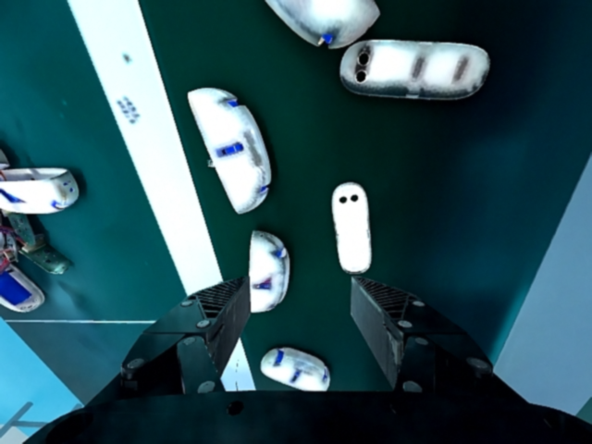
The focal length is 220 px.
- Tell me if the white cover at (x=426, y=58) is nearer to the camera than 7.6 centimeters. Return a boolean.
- False
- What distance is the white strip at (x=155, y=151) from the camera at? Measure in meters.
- I'd say 0.199 meters.
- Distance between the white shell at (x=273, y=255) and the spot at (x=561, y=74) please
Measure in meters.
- Straight line: 0.249 meters.
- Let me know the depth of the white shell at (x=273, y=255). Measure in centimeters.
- About 20.6 centimeters.
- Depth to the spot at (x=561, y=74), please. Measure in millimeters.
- About 152 millimeters from the camera.
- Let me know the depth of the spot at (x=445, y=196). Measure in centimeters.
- That's 19.5 centimeters.
